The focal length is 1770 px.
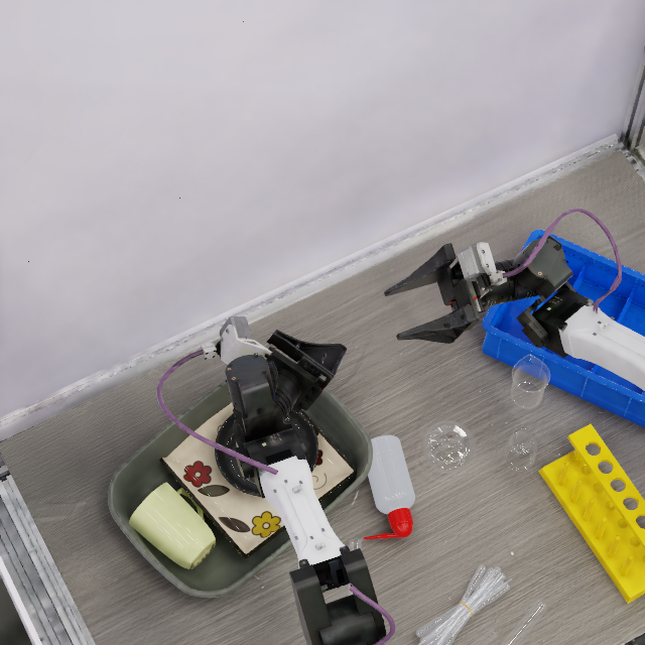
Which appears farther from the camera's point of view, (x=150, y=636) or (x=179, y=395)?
(x=179, y=395)

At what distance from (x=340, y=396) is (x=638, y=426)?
44.9 centimetres

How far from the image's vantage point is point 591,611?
2.51 metres

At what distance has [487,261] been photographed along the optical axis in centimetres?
230.6

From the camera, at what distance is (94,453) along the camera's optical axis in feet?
8.62

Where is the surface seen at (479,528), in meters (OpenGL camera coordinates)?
(0.228, -0.300, -2.569)

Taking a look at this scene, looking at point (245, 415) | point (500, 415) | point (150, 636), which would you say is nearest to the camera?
point (245, 415)

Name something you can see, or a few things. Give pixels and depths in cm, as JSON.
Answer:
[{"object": "yellow test tube rack", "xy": [614, 530], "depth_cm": 255.1}, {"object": "clear glass vessel", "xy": [533, 387], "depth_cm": 267.4}, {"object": "small clear glass bottle", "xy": [523, 447], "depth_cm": 255.3}, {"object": "clear glass test tube", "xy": [532, 618], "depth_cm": 248.3}, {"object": "white wash bottle", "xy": [394, 472], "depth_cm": 254.8}, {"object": "pale yellow mug", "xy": [159, 513], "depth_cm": 248.6}]

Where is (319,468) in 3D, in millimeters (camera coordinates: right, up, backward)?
(-4, -215, -2605)

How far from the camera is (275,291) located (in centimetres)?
276.6

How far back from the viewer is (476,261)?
2291 millimetres

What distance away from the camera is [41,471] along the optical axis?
2614 mm

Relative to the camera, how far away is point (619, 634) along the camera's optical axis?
2.49 metres

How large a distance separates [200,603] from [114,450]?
0.896 feet

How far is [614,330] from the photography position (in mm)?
2327

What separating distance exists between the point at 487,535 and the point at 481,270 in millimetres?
465

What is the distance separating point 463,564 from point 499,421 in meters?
0.23

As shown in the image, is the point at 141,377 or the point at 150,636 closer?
the point at 150,636
